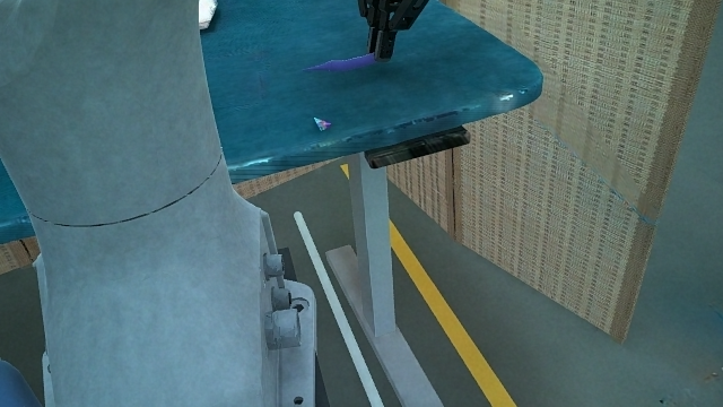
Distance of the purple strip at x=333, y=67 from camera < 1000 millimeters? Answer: yes
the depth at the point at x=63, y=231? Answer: 304 millimeters
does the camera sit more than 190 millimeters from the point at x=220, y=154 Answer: yes
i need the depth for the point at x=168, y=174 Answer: 301 millimeters
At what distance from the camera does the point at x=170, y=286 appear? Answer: 313 millimeters
